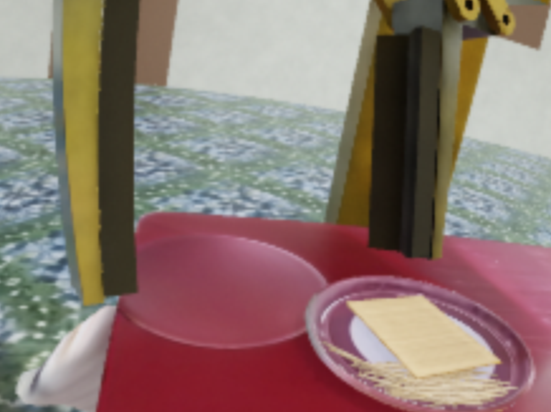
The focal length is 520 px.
Find the distance between the clear round plastic dish at (334, 329) and the camera. (in metres)
0.306
How far is the flat tan wooden panel at (395, 322) away from the clear round plastic dish at (334, 329)? (in metres)
0.042
what is distance of the flat tan wooden panel at (395, 322) to the camera
(in metres)
0.316
At what distance from the camera does pixel (94, 168) appear? (in metres)
0.099
Compute the depth of pixel (365, 175) in camera coordinates. (in metres)
0.743
Roughly how far is pixel (94, 168) from pixel (329, 307) in the actual scene? (in metres)
0.254
How far does pixel (451, 137) lie from the point of view of this shot? (in metres)
0.146
By what amount is pixel (329, 307) deeper than pixel (94, 16)? (in metres)
0.235
